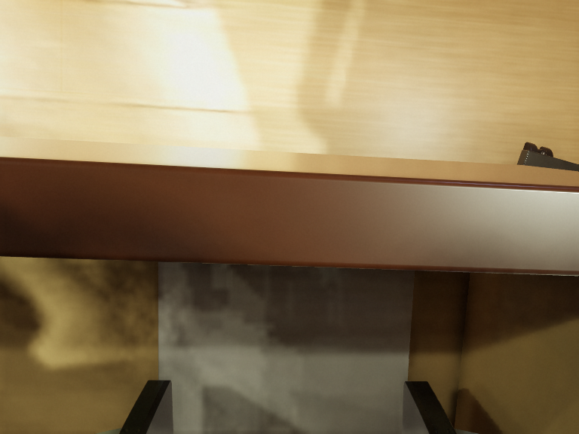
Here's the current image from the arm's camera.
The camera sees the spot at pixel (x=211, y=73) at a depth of 81.3 cm.
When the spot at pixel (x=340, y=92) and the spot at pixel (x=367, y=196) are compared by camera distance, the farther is the spot at pixel (x=340, y=92).
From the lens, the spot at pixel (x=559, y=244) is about 9.8 cm away.
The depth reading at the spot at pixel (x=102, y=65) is 79.7 cm.
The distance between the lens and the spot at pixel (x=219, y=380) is 19.4 cm.
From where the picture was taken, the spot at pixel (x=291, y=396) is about 19.8 cm away.
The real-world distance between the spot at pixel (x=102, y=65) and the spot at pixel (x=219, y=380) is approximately 69.8 cm.
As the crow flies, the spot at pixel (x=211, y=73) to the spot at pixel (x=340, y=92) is 18.5 cm.
